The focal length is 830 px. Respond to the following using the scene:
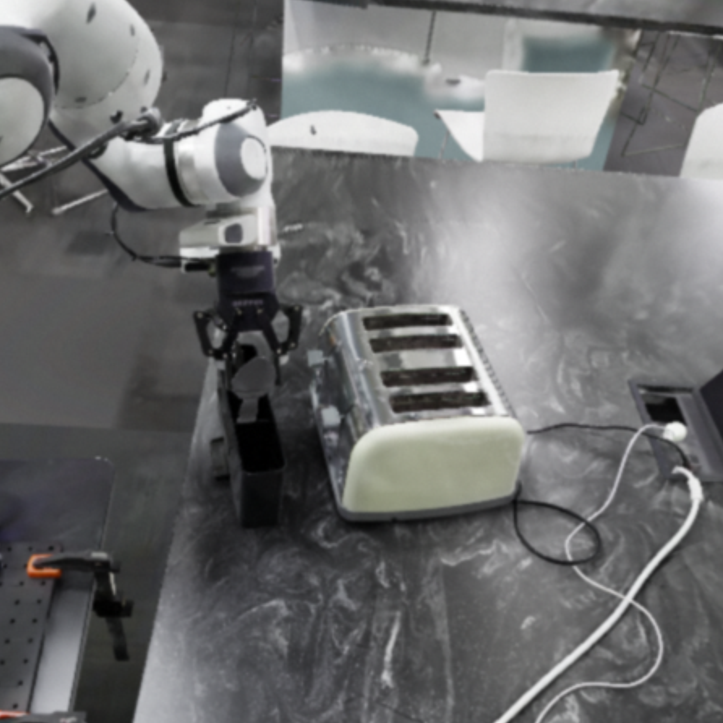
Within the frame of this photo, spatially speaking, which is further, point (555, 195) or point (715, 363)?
point (555, 195)

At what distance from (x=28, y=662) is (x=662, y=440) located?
0.934m

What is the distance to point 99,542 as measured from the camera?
1.074 m

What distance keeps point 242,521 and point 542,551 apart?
41.0 centimetres

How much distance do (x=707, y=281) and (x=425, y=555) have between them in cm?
94.9

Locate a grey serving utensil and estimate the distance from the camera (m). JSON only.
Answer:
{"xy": [265, 373], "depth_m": 1.027}

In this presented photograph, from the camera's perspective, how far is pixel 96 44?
64.2cm

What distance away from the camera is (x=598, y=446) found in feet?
4.295

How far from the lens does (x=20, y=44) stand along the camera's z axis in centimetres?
55.1

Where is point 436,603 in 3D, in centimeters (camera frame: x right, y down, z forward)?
(9.6, 30.8, 106.6)

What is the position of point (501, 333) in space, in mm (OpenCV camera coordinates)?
(254, -52, 1509)

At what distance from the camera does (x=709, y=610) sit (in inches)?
43.20

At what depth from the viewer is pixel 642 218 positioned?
188.0cm

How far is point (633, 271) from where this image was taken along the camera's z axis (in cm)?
170.5

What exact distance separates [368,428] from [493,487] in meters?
0.214

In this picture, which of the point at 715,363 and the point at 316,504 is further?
the point at 715,363

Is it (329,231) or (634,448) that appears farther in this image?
(329,231)

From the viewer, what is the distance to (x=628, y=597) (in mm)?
1087

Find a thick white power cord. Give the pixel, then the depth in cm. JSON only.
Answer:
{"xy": [577, 654], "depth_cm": 102.2}
